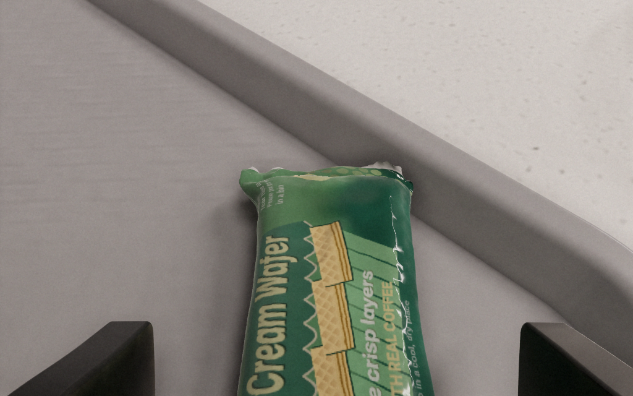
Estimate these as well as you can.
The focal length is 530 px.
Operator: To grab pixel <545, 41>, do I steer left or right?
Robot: right
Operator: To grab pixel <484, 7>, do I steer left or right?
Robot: right
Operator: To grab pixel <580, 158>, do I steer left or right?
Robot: right
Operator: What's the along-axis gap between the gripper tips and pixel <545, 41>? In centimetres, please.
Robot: ~13.7 centimetres
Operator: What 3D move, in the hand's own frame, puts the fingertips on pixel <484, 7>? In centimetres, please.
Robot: right: 7.5 centimetres; up: 11.0 centimetres; forward: 15.8 centimetres
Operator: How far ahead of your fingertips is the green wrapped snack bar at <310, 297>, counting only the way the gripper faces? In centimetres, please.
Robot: ~1.5 centimetres
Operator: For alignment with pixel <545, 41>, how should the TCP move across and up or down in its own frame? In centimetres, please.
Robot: right: 9.6 centimetres; up: 9.0 centimetres
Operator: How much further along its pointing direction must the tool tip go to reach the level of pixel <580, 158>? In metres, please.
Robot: ~0.087 metres
